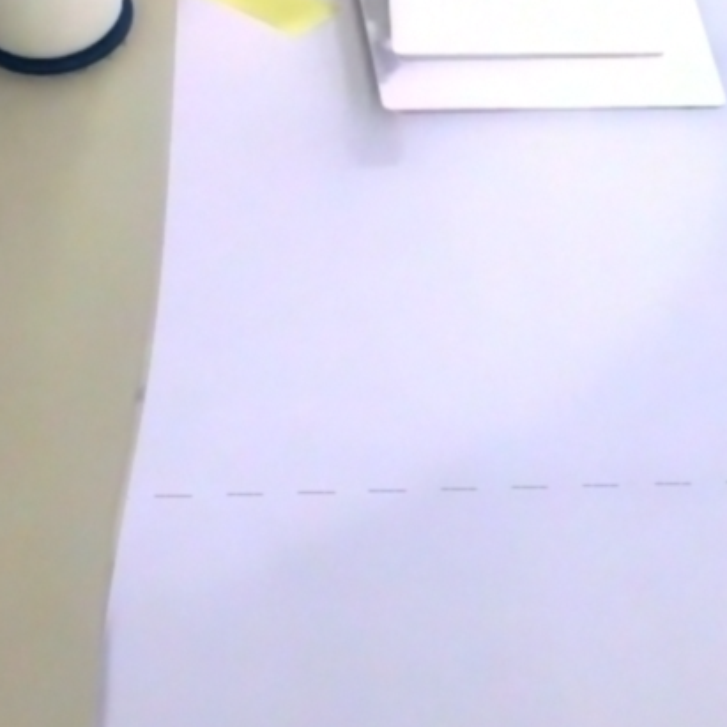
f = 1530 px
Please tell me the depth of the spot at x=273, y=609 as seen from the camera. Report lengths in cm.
44.2 cm

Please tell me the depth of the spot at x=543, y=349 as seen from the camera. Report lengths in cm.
48.7 cm

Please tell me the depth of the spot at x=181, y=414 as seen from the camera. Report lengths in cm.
47.7 cm

